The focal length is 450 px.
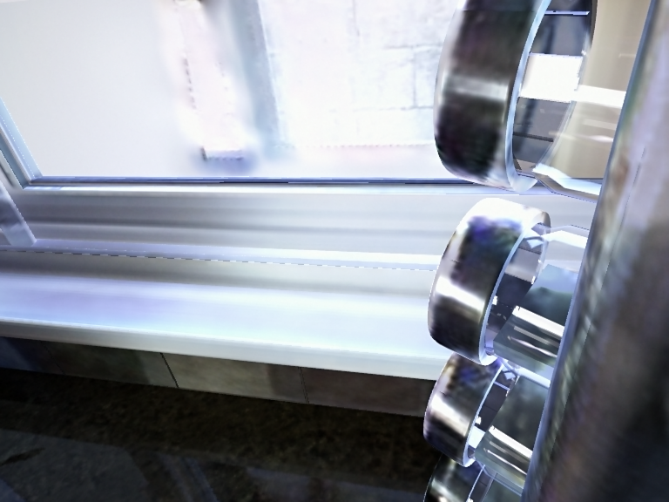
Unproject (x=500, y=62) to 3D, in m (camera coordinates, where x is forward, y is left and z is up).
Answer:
(0.078, -0.029, 0.033)

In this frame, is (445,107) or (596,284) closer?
(596,284)

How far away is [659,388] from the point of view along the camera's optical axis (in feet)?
0.171

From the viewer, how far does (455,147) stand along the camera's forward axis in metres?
0.091

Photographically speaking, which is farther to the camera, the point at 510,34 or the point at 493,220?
the point at 493,220

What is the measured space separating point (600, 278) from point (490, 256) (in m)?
0.055

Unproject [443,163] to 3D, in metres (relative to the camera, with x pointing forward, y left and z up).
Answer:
(0.099, -0.024, 0.019)

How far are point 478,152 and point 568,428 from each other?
51 millimetres

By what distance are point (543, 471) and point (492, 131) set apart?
6.3cm

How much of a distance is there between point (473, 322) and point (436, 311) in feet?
0.033

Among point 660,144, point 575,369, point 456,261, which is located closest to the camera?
point 660,144

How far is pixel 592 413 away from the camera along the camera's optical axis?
6.3 cm

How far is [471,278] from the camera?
0.111 m

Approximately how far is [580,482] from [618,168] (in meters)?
0.051

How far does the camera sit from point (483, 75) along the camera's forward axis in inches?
3.15

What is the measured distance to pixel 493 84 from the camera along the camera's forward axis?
0.079m

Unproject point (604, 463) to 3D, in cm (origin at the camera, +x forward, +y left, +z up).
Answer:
(6.4, -3.9, -3.0)

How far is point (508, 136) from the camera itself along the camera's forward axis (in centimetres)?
8.3

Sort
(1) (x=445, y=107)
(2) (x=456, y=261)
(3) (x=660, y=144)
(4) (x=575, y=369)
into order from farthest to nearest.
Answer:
1. (2) (x=456, y=261)
2. (1) (x=445, y=107)
3. (4) (x=575, y=369)
4. (3) (x=660, y=144)

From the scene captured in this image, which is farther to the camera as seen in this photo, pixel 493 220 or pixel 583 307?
pixel 493 220

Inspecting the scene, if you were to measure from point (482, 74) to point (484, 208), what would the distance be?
47 millimetres

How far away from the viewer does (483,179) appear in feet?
0.317

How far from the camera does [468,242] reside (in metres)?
0.114
